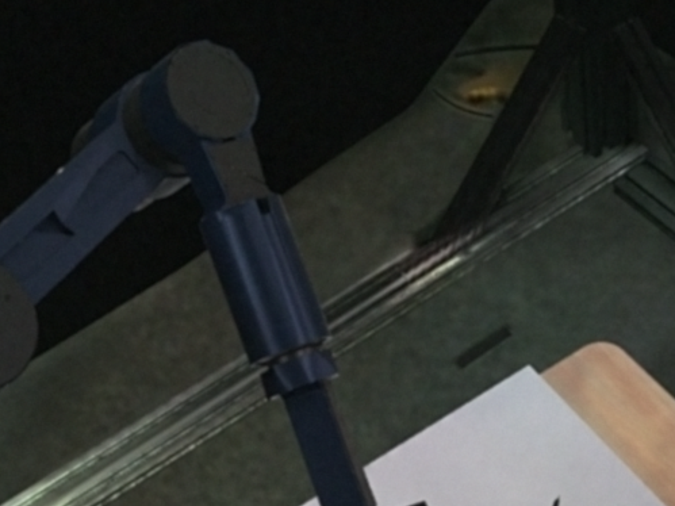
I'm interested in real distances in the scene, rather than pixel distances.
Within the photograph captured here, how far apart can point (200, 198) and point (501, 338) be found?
1.578m

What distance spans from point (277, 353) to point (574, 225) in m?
1.728

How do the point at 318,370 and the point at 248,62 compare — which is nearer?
the point at 318,370

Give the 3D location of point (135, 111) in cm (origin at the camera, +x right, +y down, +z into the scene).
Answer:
(-14.0, -9.8, 141.3)

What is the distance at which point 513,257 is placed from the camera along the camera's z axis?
9.956ft

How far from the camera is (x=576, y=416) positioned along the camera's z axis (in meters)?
1.977

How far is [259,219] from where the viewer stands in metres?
1.367

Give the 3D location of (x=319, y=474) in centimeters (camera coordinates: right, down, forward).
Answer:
(-1.2, 14.8, 135.5)

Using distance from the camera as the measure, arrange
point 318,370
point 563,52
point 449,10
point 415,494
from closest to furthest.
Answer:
1. point 318,370
2. point 415,494
3. point 563,52
4. point 449,10

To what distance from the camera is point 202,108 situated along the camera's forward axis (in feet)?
4.535

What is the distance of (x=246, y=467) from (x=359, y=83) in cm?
66.1

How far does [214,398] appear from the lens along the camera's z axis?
9.516 feet

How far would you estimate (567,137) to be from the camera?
125.47 inches

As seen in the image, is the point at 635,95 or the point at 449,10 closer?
the point at 635,95

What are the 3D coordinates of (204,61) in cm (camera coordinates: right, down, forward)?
(-9.1, -13.1, 139.6)

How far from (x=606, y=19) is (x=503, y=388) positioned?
3.431ft

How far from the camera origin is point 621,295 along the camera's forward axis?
2.959 m

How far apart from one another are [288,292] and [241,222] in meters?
0.057

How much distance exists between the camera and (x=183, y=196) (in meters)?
3.000

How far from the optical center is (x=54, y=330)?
9.844 feet

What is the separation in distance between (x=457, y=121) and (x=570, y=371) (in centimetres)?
124.8

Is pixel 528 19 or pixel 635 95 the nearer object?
pixel 635 95

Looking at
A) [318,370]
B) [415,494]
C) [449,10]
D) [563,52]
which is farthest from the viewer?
[449,10]
